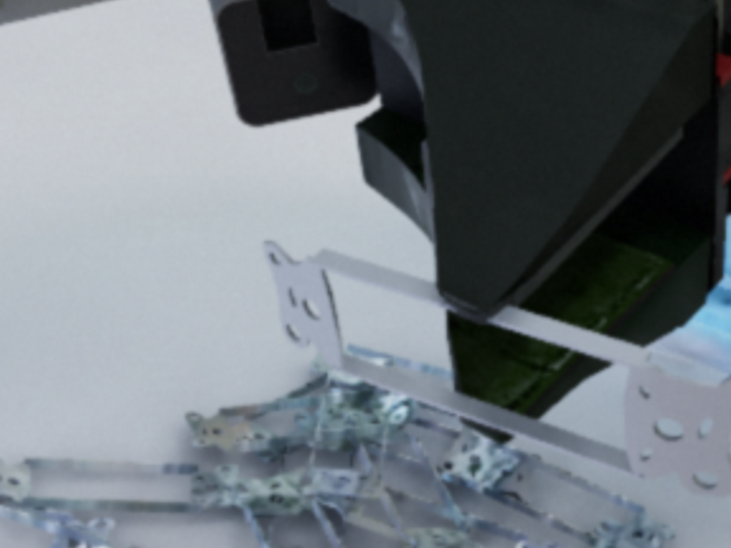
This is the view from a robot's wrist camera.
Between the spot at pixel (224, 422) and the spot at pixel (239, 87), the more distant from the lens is the spot at pixel (224, 422).
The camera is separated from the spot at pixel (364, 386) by 66.5 centimetres.
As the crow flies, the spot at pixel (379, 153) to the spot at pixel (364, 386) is 30.6 centimetres.
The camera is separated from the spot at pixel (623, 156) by 27.8 centimetres.
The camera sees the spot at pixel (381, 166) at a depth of 37.3 centimetres.
